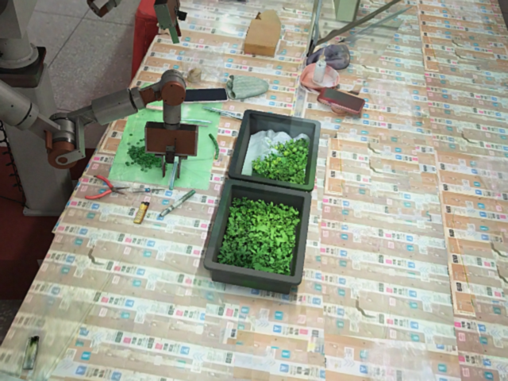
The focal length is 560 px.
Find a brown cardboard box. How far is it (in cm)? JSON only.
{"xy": [264, 27], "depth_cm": 220.5}
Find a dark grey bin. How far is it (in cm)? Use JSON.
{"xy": [294, 128], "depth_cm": 184.2}
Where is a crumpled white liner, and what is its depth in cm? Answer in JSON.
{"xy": [255, 140], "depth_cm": 185.6}
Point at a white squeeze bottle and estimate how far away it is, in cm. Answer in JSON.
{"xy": [319, 79], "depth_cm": 211.4}
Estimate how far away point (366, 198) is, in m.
1.741
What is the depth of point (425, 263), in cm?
158.3
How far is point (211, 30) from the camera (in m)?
2.325
